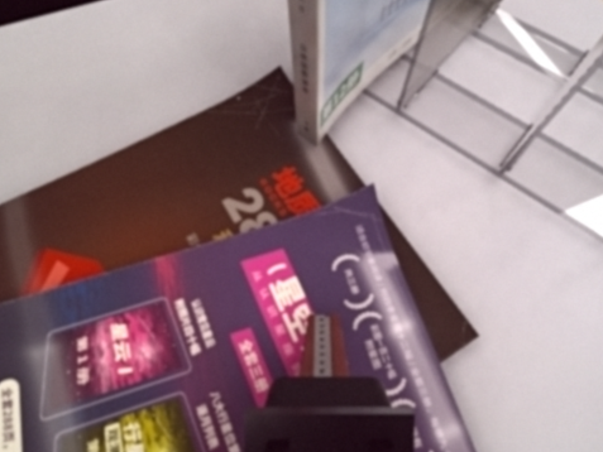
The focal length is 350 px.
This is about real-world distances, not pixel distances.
The direct distance between the spot at <17, 333> and the spot at <594, 325> works out to 30 cm.
The direct distance between the spot at <502, 104> and the spot at <259, 18> works out to 19 cm.
The direct distance between the spot at <34, 366> and the spot at <39, 243> works out to 7 cm.
